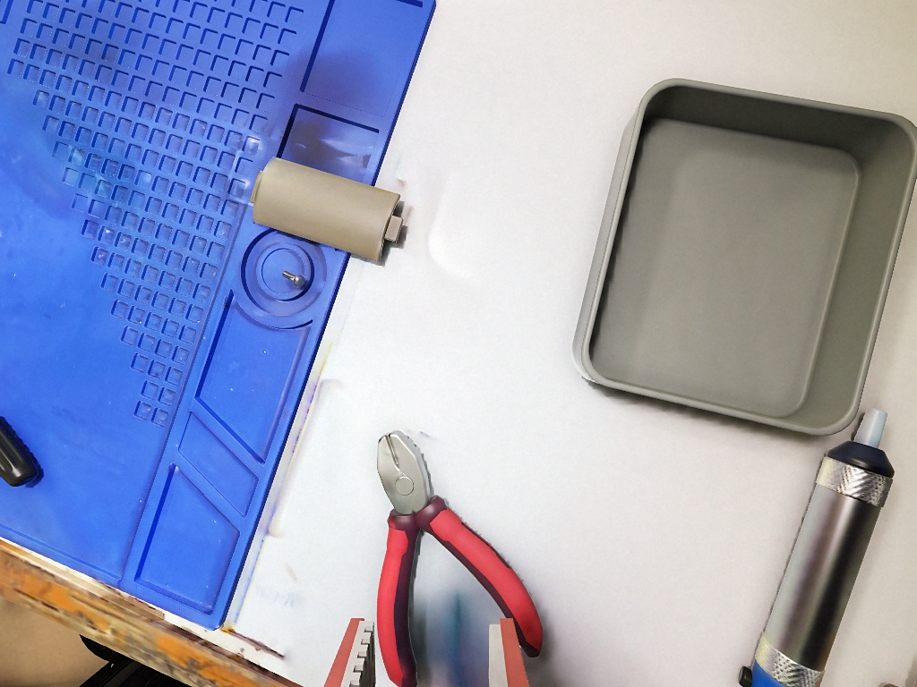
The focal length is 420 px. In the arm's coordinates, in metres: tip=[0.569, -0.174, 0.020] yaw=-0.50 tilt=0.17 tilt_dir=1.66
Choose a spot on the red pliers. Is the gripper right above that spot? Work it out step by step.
Red pliers: at (415, 498)
Going straight down, the gripper lands at: (453, 548)
Error right in the image ≈ -0.015 m
Error up in the image ≈ 0.025 m
Image right, in the arm's axes = (cos(yaw), sin(yaw)) = (cos(-0.50), sin(-0.50)) = (0.878, -0.479)
Image up, in the arm's axes = (-sin(yaw), cos(yaw)) = (0.479, 0.878)
Move = error right × image right + error up × image up = -0.015 × (0.878, -0.479) + 0.025 × (0.479, 0.878) = (-0.001, 0.029) m
New position = tip + move = (0.569, -0.174) + (-0.001, 0.029) = (0.568, -0.145) m
Length of the move = √((-0.001)² + 0.029²) = 0.029 m
Lined up (within 0.02 m)? 0.029 ≥ 0.02, so no
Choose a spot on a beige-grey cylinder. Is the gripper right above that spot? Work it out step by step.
Beige-grey cylinder: at (298, 204)
Going straight down, the gripper lands at: (453, 548)
Error right in the image ≈ -0.065 m
Error up in the image ≈ 0.147 m
Image right, in the arm's axes = (cos(yaw), sin(yaw)) = (cos(-0.50), sin(-0.50)) = (0.878, -0.479)
Image up, in the arm's axes = (-sin(yaw), cos(yaw)) = (0.479, 0.878)
Move = error right × image right + error up × image up = -0.065 × (0.878, -0.479) + 0.147 × (0.479, 0.878) = (0.013, 0.160) m
New position = tip + move = (0.569, -0.174) + (0.013, 0.160) = (0.582, -0.014) m
Length of the move = √(0.013² + 0.160²) = 0.161 m
Lined up (within 0.02 m)? 0.161 ≥ 0.02, so no
